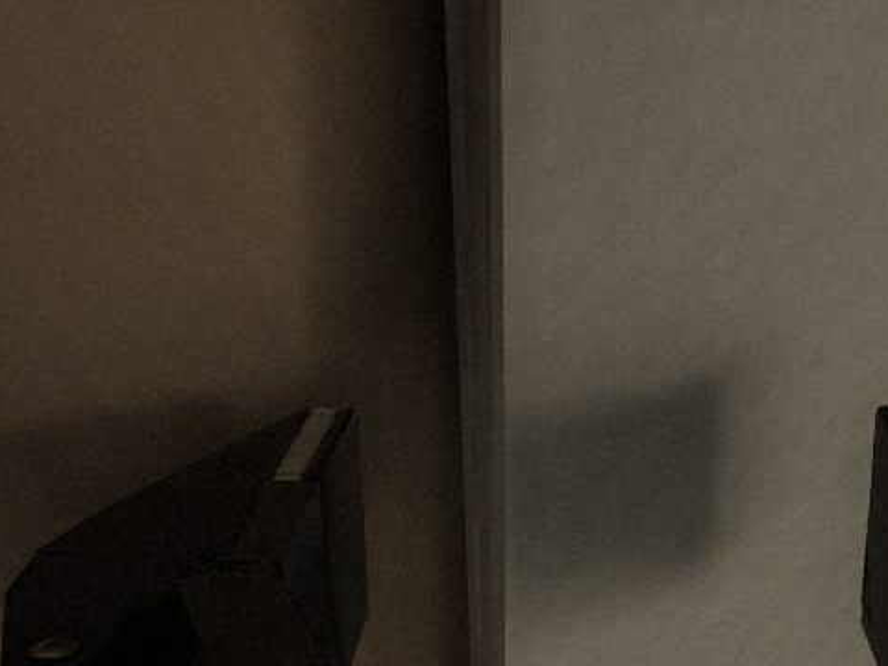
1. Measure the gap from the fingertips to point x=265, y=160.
About 0.057 meters
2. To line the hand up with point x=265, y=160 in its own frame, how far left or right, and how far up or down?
Left by 0.040 meters / up by 0.040 meters
